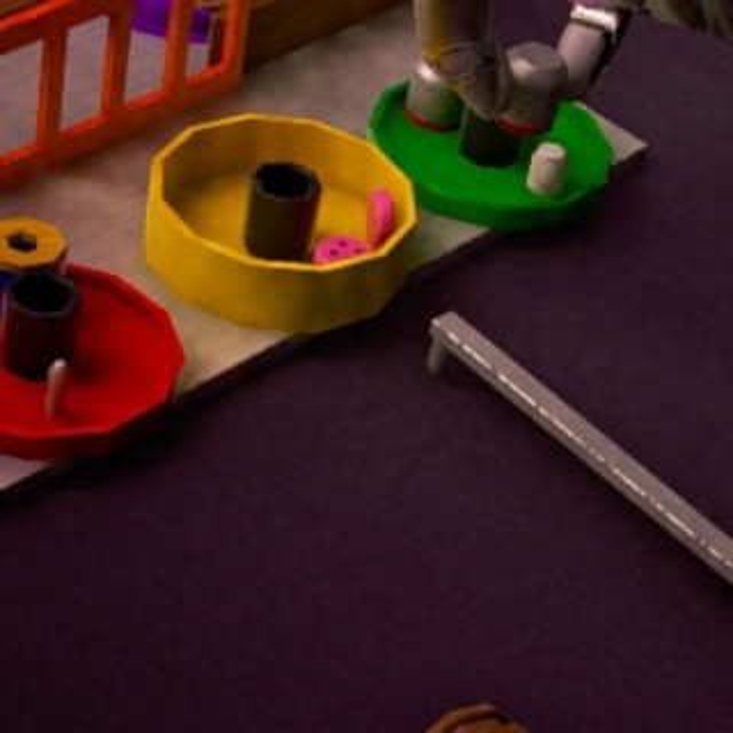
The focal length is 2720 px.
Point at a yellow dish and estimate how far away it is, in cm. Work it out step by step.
Location: (266, 179)
Endpoints: (146, 210), (414, 237)
Span in the image = sqrt((414 - 146)**2 + (237 - 210)**2) = 269 px
True span ~ 7.4 cm
Distance from the camera = focal length * true span / span in the image = 2720 * 7.4 / 269 = 74.8 cm
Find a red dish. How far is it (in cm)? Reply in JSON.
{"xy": [95, 369], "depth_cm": 71.9}
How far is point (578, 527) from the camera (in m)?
0.721
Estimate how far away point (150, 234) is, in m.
0.758
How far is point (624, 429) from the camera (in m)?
0.757
